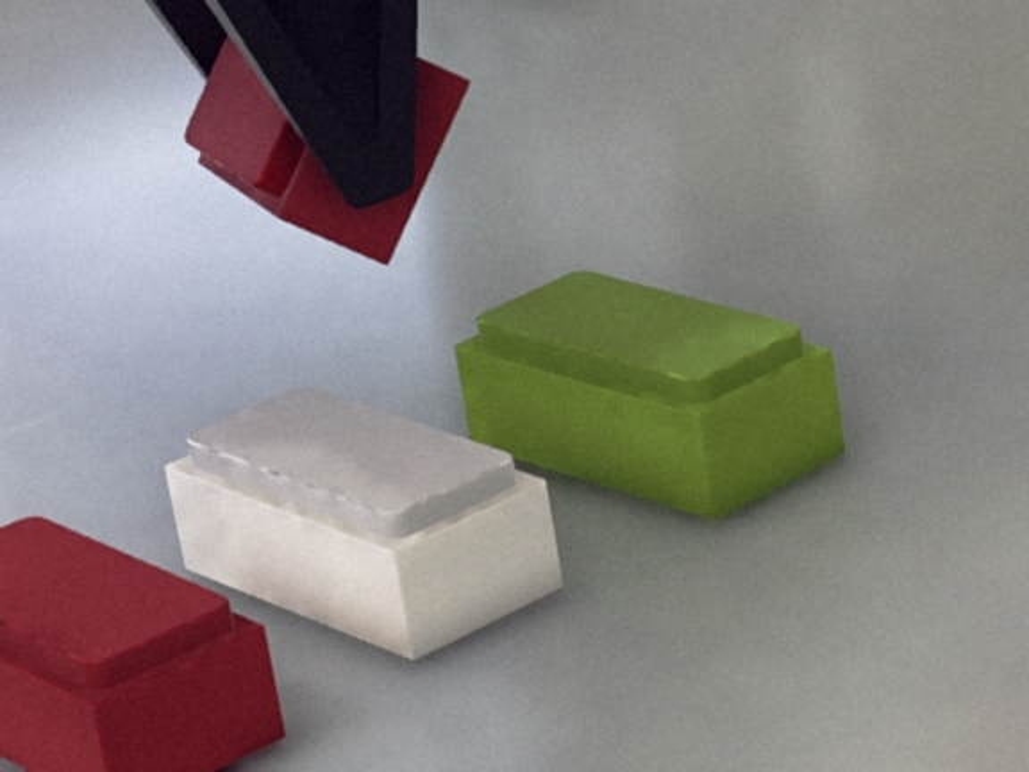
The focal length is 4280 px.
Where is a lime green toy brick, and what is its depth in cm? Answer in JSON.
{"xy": [672, 408], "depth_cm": 71.0}
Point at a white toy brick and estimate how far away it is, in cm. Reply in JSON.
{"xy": [261, 490], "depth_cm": 70.0}
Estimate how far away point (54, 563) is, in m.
0.673
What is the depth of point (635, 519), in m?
0.720
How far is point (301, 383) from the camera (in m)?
0.800
